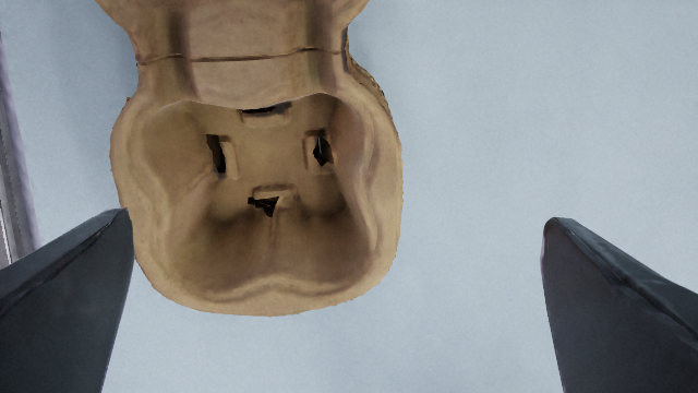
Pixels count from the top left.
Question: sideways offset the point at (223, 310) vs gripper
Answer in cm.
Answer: It comes to 4.8 cm left.

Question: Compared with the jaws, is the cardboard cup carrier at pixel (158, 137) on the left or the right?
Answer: For the cardboard cup carrier at pixel (158, 137), it's left.

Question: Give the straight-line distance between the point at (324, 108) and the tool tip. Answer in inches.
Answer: Around 6.2 in, I'd say.

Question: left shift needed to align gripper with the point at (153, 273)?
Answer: Yes.

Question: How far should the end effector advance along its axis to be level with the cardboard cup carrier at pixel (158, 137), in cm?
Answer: It's 9.2 cm.

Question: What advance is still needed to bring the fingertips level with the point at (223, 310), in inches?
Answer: Roughly 1.9 in ahead of the tips.

